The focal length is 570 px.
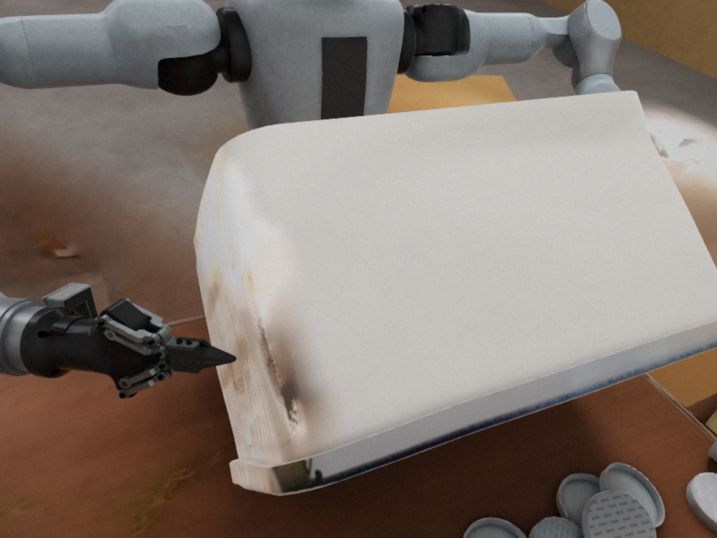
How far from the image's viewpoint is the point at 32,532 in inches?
25.93

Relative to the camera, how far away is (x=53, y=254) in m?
2.204

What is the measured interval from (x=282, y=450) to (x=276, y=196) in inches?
7.92

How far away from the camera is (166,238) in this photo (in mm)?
2349

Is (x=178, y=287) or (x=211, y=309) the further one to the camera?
(x=178, y=287)

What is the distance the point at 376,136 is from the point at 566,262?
223mm

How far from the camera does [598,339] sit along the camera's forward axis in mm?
535

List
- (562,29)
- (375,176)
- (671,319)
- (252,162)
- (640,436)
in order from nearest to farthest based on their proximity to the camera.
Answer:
(252,162), (375,176), (671,319), (640,436), (562,29)

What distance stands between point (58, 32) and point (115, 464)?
546 mm

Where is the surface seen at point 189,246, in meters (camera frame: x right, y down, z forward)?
(-0.680, -0.090, 2.320)

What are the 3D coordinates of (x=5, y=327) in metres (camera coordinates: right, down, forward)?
(-0.326, 0.054, 0.538)

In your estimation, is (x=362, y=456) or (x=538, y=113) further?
(x=538, y=113)

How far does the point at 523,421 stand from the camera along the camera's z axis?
0.843 metres

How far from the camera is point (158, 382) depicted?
2.753 ft

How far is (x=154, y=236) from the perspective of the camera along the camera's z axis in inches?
92.52

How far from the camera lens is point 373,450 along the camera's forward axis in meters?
0.425

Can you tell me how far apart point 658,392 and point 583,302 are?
48.7 cm
